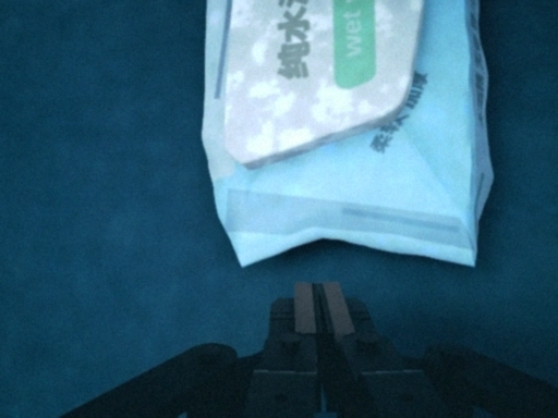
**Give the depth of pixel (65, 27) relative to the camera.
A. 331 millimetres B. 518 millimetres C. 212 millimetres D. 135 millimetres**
A. 331 millimetres

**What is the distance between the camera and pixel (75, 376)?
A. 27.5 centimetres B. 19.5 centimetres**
A. 27.5 centimetres

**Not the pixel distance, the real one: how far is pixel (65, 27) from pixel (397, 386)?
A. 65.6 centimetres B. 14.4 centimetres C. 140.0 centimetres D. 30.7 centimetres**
D. 30.7 centimetres

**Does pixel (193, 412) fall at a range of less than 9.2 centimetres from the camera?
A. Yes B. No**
B. No

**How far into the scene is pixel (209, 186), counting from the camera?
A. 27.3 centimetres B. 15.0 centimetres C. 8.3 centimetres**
A. 27.3 centimetres

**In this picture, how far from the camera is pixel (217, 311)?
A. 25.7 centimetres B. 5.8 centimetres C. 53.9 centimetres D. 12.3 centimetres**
A. 25.7 centimetres

